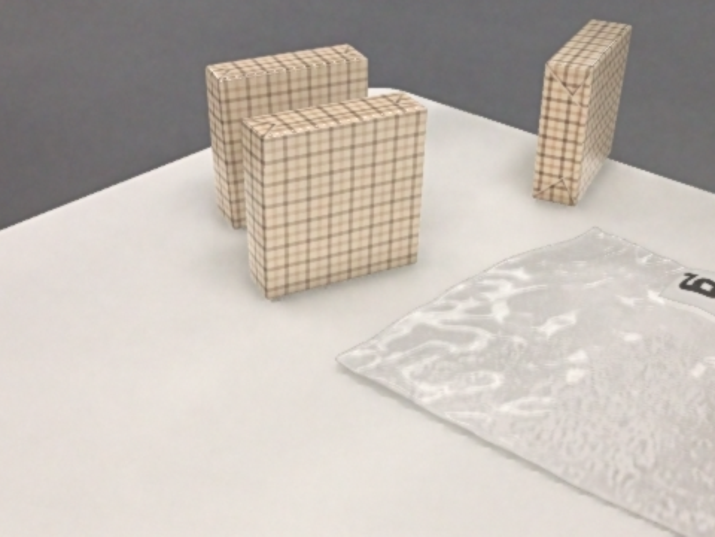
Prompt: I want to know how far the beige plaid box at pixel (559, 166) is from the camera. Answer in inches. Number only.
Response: 28.0

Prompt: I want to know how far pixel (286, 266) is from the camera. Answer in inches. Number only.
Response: 24.2

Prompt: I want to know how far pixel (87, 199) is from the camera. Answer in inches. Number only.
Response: 29.0

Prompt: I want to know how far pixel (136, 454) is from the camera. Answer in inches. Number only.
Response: 20.0

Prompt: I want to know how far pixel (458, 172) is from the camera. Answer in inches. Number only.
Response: 30.4

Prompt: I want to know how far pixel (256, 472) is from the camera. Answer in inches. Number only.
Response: 19.5

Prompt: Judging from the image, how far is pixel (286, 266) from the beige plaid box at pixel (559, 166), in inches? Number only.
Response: 8.3

